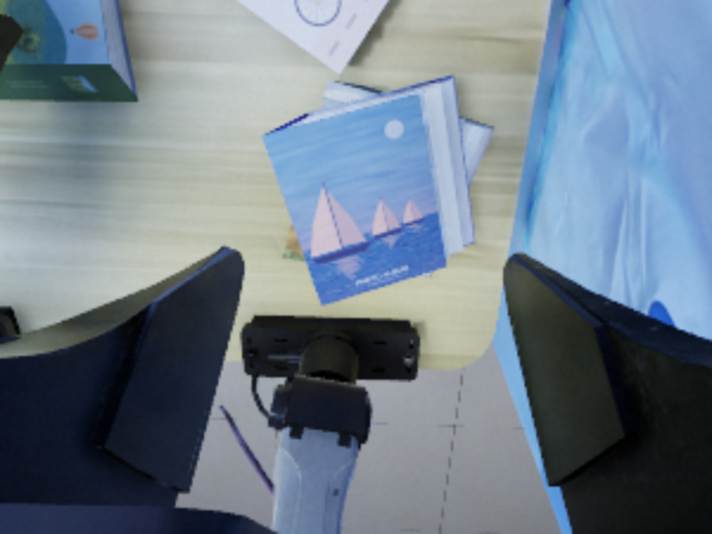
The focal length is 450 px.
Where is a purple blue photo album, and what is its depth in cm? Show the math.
Location: (380, 164)
Endpoints: (356, 99), (411, 277)
Size in the image = sqrt((411 - 356)^2 + (277 - 99)^2) = 186 px
Physical size ≈ 17.7 cm
Distance = focal length * physical size / size in the image = 450 * 17.7 / 186 = 42.8 cm
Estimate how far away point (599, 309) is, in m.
0.10
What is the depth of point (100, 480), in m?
0.08
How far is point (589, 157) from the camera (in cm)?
37.6
